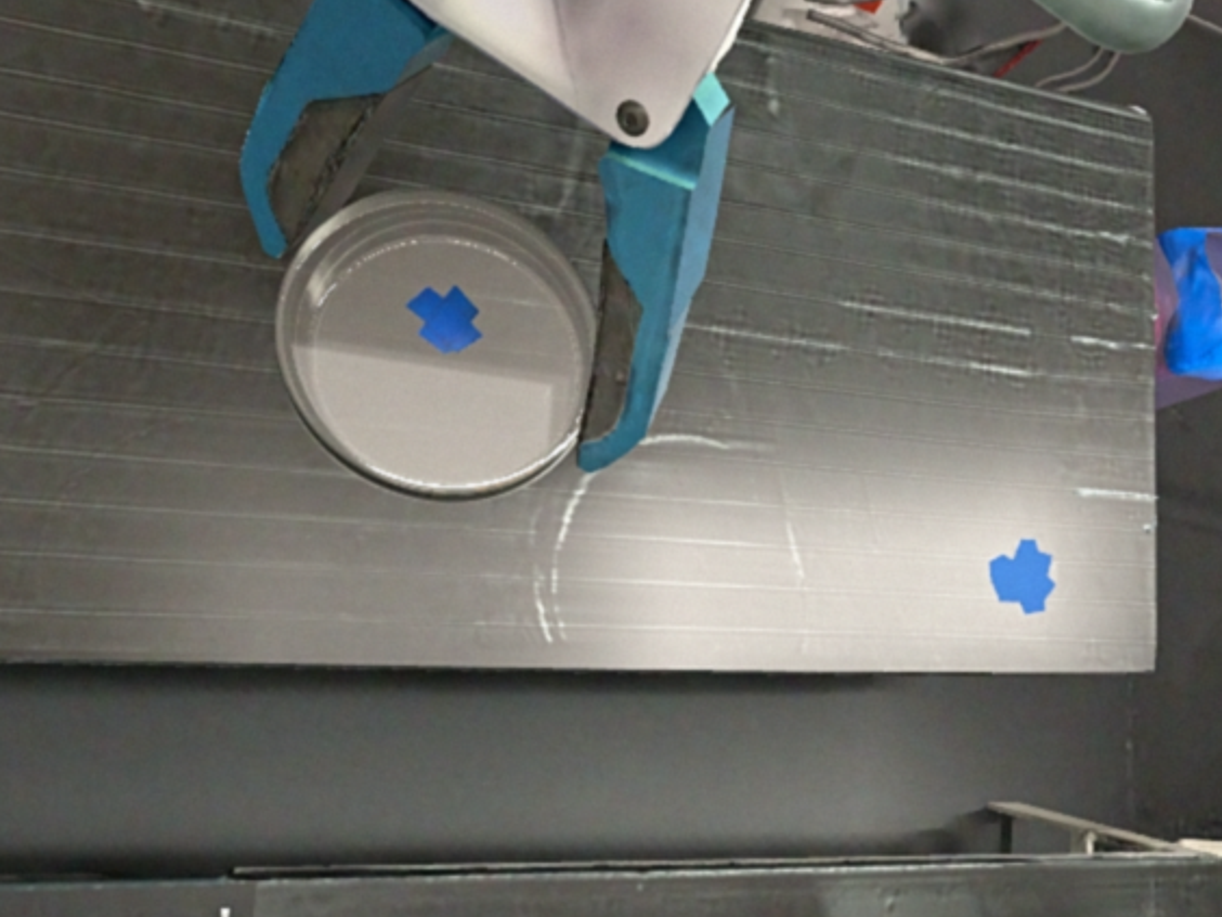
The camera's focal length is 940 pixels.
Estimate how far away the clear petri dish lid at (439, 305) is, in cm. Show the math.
Actual size ~ 9.5 cm
Endpoints: (402, 496), (463, 190)
Size in the image = sqrt((463 - 402)**2 + (496 - 190)**2) = 312 px
Depth = focal length * actual size / size in the image = 940 * 9.5 / 312 = 28.6 cm
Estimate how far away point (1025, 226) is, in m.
0.392
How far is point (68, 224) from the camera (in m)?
0.282
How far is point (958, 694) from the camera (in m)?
0.543
